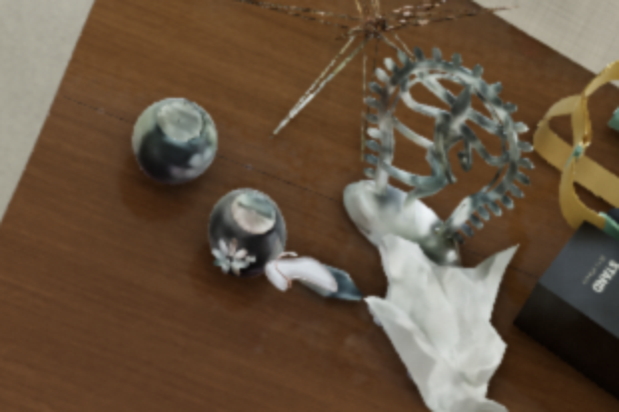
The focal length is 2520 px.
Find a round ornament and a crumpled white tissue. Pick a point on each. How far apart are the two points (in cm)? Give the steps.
Round ornament: at (168, 161), depth: about 201.3 cm
Crumpled white tissue: at (458, 353), depth: about 198.3 cm
Offset in the image plane: about 27.3 cm
Depth offset = 201.3 - 198.3 = 3.0 cm
Straight-line distance = sqrt(offset in the image plane^2 + depth offset^2) = sqrt(27.3^2 + 3.0^2) = 27.5 cm
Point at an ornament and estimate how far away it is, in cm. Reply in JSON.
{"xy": [388, 205], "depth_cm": 205.6}
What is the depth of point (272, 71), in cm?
215.3
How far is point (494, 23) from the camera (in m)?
2.25
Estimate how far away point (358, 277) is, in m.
2.04
